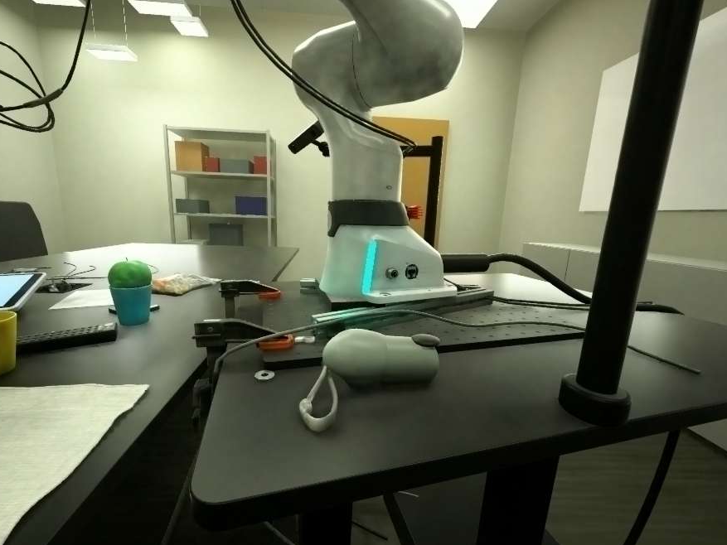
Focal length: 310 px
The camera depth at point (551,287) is 0.77 m.
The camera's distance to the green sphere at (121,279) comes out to 0.61 m.
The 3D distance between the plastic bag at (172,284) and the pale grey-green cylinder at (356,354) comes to 0.84 m.
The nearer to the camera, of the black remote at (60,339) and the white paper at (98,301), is the black remote.
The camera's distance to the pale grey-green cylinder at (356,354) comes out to 0.27 m.
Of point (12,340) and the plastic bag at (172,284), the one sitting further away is the plastic bag at (172,284).
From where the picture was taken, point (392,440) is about 0.23 m away.
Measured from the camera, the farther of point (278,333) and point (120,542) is point (120,542).
